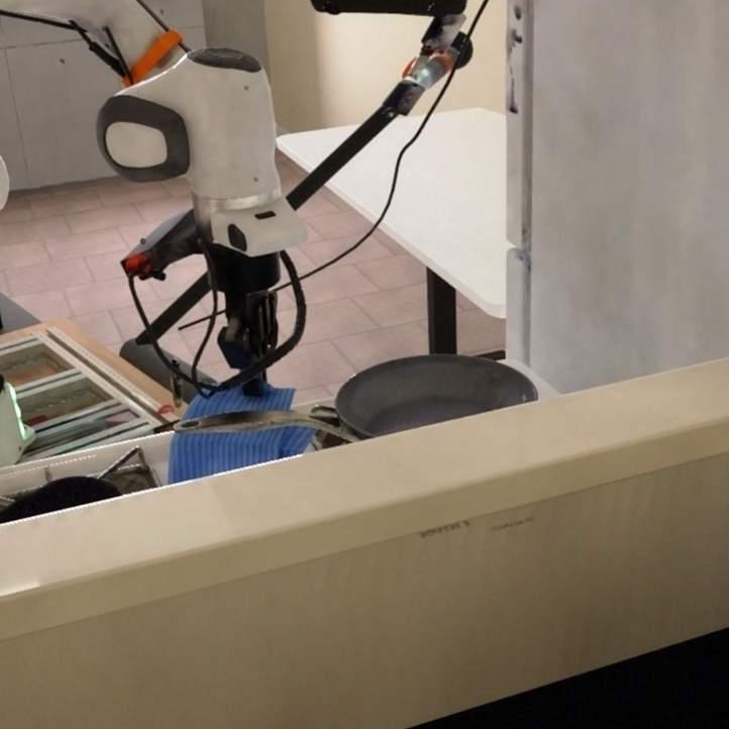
From the viewpoint of this photo, the burner grate located at (118, 463) is 119.7 centimeters away.
From the viewpoint of this photo, the spot at (349, 605) is 68.9 centimeters away.
From the viewpoint of this photo, the spot at (565, 22) is 123.1 centimeters away.
From the viewpoint of this photo, the spot at (481, 191) is 260.0 centimeters away.
From the viewpoint of this photo, the spot at (545, 106) is 130.7 centimeters away.
From the viewpoint of this photo, the spot at (257, 565) is 63.9 centimeters away.
The spot at (163, 75) is farther from the camera than the spot at (638, 382) by 34.4 centimeters.
